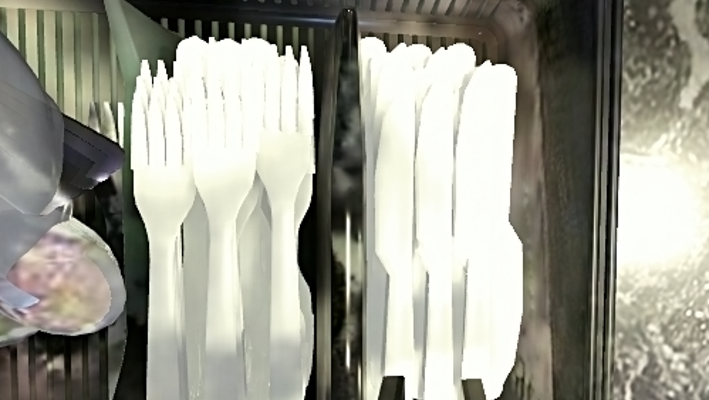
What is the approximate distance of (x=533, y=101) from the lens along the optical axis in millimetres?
233

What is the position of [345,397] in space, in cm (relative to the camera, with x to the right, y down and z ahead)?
(-0.3, 8.0, 21.9)

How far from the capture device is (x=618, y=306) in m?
0.274

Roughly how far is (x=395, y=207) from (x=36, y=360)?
172 mm

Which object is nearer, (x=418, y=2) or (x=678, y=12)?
(x=418, y=2)

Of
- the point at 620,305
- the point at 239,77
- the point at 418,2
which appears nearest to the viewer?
the point at 239,77

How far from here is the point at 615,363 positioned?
0.899 ft

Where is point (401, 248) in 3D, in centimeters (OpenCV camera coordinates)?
(2.0, 2.0, 22.3)

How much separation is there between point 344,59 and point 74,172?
9.6 centimetres

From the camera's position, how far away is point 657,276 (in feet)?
0.902

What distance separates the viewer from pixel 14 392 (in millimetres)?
255

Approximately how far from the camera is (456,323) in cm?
23.6

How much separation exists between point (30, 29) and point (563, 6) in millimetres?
223

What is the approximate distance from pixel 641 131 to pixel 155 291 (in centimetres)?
24.4

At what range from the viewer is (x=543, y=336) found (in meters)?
0.223

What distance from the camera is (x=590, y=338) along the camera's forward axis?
0.193 meters

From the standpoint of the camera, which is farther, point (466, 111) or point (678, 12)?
point (678, 12)
